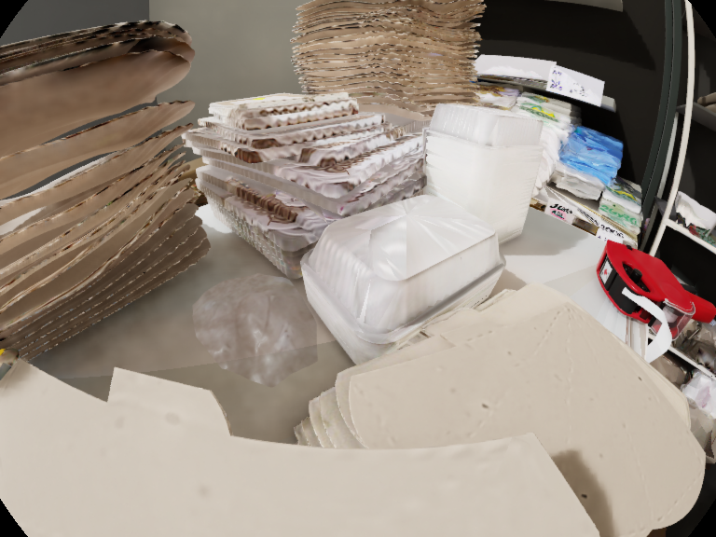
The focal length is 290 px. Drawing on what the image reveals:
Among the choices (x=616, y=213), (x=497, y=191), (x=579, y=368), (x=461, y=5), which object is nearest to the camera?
(x=579, y=368)

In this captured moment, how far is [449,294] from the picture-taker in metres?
0.233

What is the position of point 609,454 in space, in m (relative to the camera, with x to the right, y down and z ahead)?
(0.155, 0.115, 0.107)

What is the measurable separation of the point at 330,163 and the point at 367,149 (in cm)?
6.6

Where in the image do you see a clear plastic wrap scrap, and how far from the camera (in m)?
[270, 313], 0.263 m

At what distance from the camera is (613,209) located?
2.178 feet

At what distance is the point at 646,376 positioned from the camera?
143mm

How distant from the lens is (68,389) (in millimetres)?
63

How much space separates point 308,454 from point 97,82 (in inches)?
10.02

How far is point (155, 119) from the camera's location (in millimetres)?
181

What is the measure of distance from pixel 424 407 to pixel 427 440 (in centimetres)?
2.1

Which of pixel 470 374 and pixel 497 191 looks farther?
pixel 497 191

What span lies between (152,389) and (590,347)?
27.4 cm

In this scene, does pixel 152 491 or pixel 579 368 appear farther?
pixel 579 368

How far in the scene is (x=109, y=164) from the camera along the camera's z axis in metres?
0.160

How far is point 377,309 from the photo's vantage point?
19.7 centimetres

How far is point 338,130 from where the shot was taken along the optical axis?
0.307 meters

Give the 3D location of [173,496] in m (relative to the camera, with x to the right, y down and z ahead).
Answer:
(-0.045, 0.056, 0.047)
